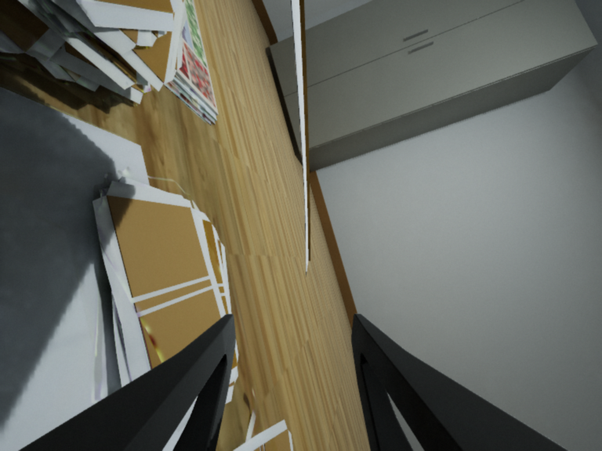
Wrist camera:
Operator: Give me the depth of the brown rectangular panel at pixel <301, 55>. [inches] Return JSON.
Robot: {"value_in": 3.5}
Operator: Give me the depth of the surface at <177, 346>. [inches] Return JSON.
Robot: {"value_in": 13.4}
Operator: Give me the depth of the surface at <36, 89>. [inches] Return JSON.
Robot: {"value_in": 11.1}
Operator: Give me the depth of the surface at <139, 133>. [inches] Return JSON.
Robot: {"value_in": 16.4}
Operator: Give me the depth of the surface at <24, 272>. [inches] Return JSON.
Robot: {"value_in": 8.8}
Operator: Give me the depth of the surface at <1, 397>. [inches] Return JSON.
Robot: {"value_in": 7.5}
